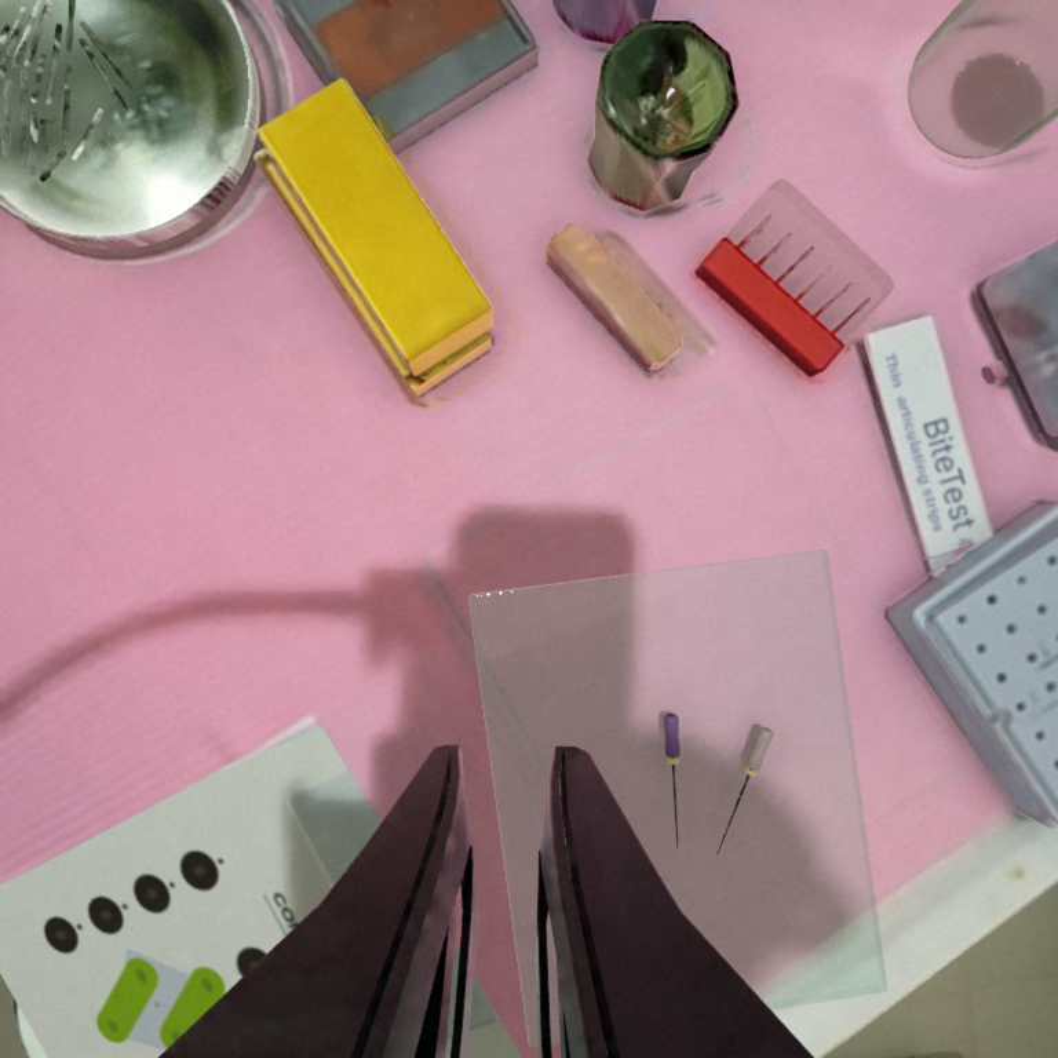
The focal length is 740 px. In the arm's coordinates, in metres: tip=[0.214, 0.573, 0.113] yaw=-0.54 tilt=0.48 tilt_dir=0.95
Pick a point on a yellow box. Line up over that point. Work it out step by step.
Yellow box: pixel (327, 146)
Spot straight below the gripper: (498, 668)
Offset right in the picture ≈ -0.038 m
Offset up in the picture ≈ 0.117 m
Picture right, in the arm's axes = (cos(yaw), sin(yaw)) = (cos(-0.54), sin(-0.54)) = (0.858, -0.514)
Picture up, in the arm's axes = (-sin(yaw), cos(yaw)) = (0.514, 0.858)
Move = offset right · picture right + offset up · picture up = -0.038 · (0.858, -0.514) + 0.117 · (0.514, 0.858) = (0.028, 0.120) m
New position = tip + move = (0.214, 0.573) + (0.028, 0.120) = (0.242, 0.693) m
Distance to move = √(0.028² + 0.120²) = 0.123 m
Already lined up (within 0.02 m)? 0.123 ≥ 0.02, so no
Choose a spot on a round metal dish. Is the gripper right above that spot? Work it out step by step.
Round metal dish: pixel (164, 186)
Spot straight below the gripper: (498, 668)
Offset right in the picture ≈ -0.081 m
Offset up in the picture ≈ 0.118 m
Picture right, in the arm's axes = (cos(yaw), sin(yaw)) = (cos(-0.54), sin(-0.54)) = (0.858, -0.514)
Picture up, in the arm's axes = (-sin(yaw), cos(yaw)) = (0.514, 0.858)
Move = offset right · picture right + offset up · picture up = -0.081 · (0.858, -0.514) + 0.118 · (0.514, 0.858) = (-0.009, 0.143) m
New position = tip + move = (0.214, 0.573) + (-0.009, 0.143) = (0.205, 0.716) m
Distance to move = √((-0.009)² + 0.143²) = 0.143 m
Lined up (within 0.02 m)? 0.143 ≥ 0.02, so no
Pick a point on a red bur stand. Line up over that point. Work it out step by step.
Red bur stand: pixel (813, 259)
Spot straight below the gripper: (498, 668)
Offset right in the picture ≈ 0.077 m
Offset up in the picture ≈ 0.101 m
Picture right, in the arm's axes = (cos(yaw), sin(yaw)) = (cos(-0.54), sin(-0.54)) = (0.858, -0.514)
Picture up, in the arm's axes = (-sin(yaw), cos(yaw)) = (0.514, 0.858)
Move = offset right · picture right + offset up · picture up = 0.077 · (0.858, -0.514) + 0.101 · (0.514, 0.858) = (0.118, 0.047) m
New position = tip + move = (0.214, 0.573) + (0.118, 0.047) = (0.332, 0.620) m
Distance to move = √(0.118² + 0.047²) = 0.127 m
Already lined up (within 0.02 m)? 0.127 ≥ 0.02, so no
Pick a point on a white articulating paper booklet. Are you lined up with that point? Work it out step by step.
White articulating paper booklet: pixel (936, 480)
Spot straight below the gripper: (498, 668)
Offset right in the picture ≈ 0.111 m
Offset up in the picture ≈ 0.047 m
Picture right, in the arm's axes = (cos(yaw), sin(yaw)) = (cos(-0.54), sin(-0.54)) = (0.858, -0.514)
Picture up, in the arm's axes = (-sin(yaw), cos(yaw)) = (0.514, 0.858)
Move = offset right · picture right + offset up · picture up = 0.111 · (0.858, -0.514) + 0.047 · (0.514, 0.858) = (0.119, -0.017) m
New position = tip + move = (0.214, 0.573) + (0.119, -0.017) = (0.333, 0.556) m
Distance to move = √(0.119² + (-0.017)²) = 0.120 m
Lined up (within 0.02 m)? 0.120 ≥ 0.02, so no
